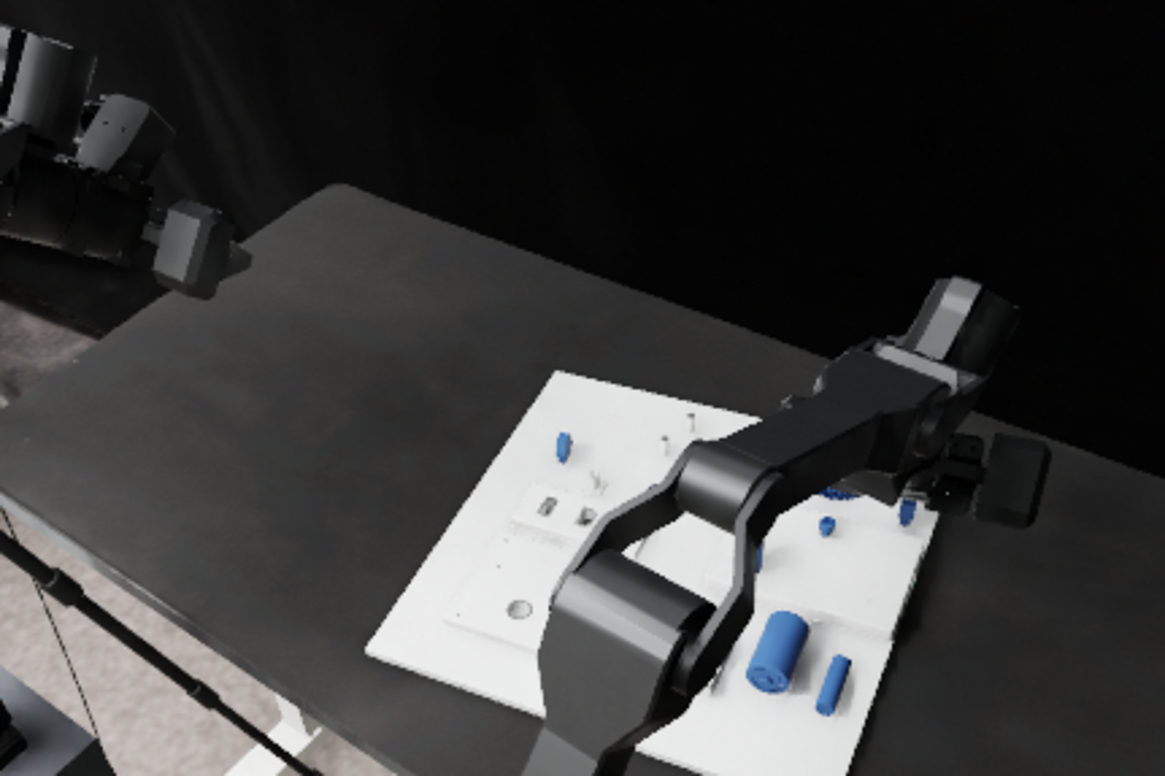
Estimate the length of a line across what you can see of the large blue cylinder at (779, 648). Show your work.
Real span ≈ 6.4 cm
Edges: (762, 692), (793, 614)
Span in the image = sqrt((793 - 762)^2 + (692 - 614)^2) = 84 px
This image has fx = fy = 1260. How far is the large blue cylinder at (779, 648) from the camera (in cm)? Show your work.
Depth = focal length * real span / span in the image = 1260 * 6.4 / 84 = 96.0 cm
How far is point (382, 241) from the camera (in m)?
1.47
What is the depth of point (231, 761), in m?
1.93
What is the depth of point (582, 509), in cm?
111.1
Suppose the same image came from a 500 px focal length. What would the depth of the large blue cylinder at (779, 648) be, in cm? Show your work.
Depth = focal length * real span / span in the image = 500 * 6.4 / 84 = 38.1 cm
